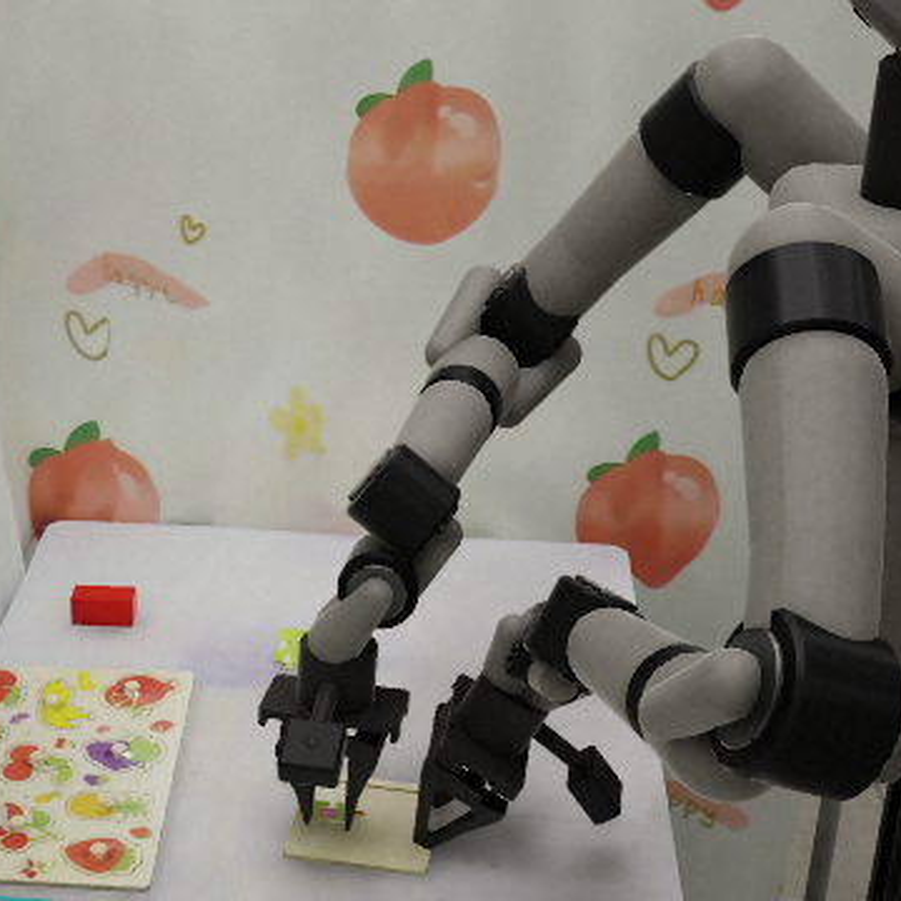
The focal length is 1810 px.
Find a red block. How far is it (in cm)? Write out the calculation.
Pixel: (106, 611)
Edge pixels: (70, 606), (137, 606)
Span in pixels = 137 - 70 = 67 px
Actual span ≈ 6.1 cm
Distance from the camera = focal length × actual span / span in pixels = 1810 × 6.1 / 67 = 164.8 cm
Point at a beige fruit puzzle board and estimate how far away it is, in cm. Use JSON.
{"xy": [43, 794], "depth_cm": 138.8}
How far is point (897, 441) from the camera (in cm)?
117.4
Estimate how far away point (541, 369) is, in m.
1.451
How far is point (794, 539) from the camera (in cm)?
91.8
